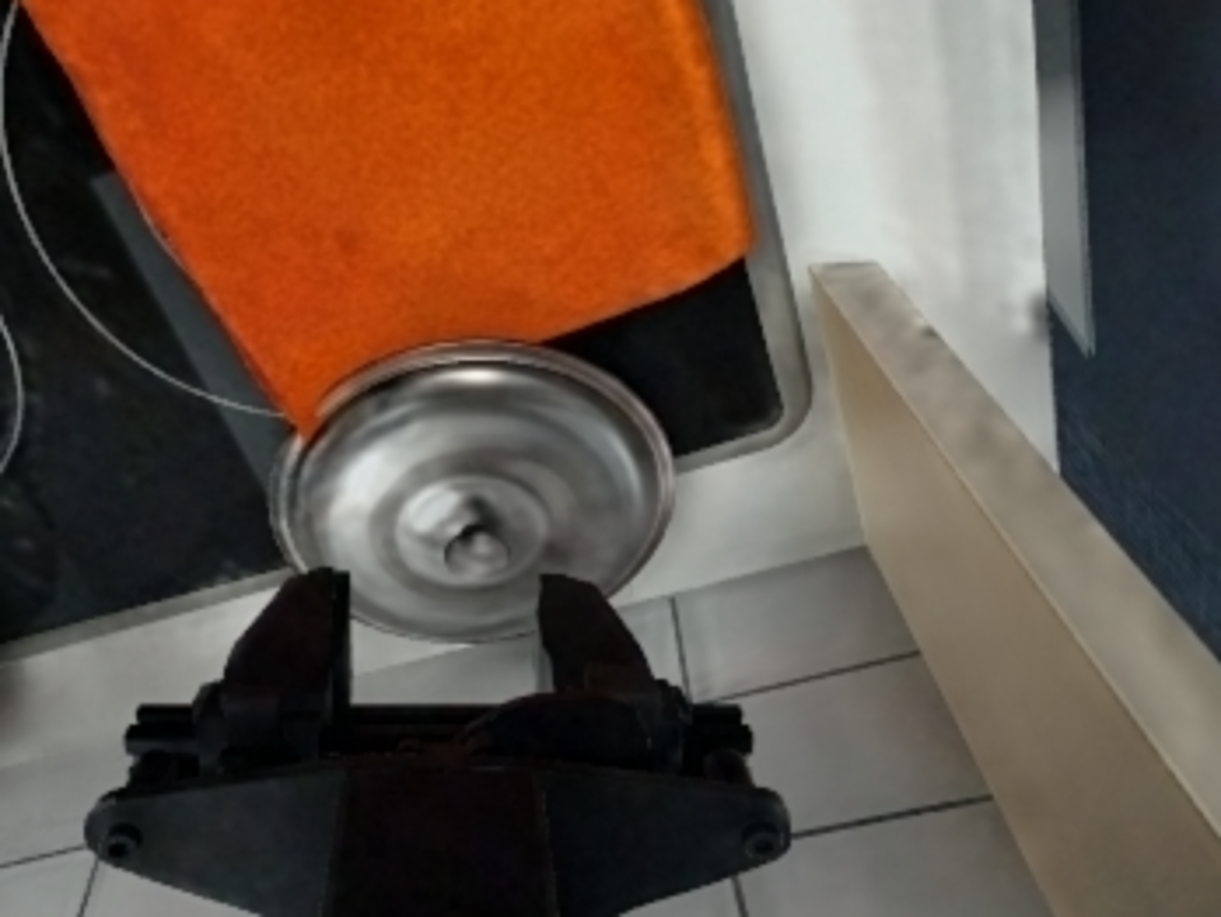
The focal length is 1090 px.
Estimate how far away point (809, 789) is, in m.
0.21
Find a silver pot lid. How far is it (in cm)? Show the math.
Location: (589, 467)
Endpoints: (270, 490), (675, 490)
Apparent size = 675 − 270 = 405 px
Physical size ≈ 8.9 cm
Depth = focal length × physical size / apparent size = 1090 × 8.9 / 405 = 24.0 cm
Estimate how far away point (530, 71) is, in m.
0.19
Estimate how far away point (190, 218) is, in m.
0.20
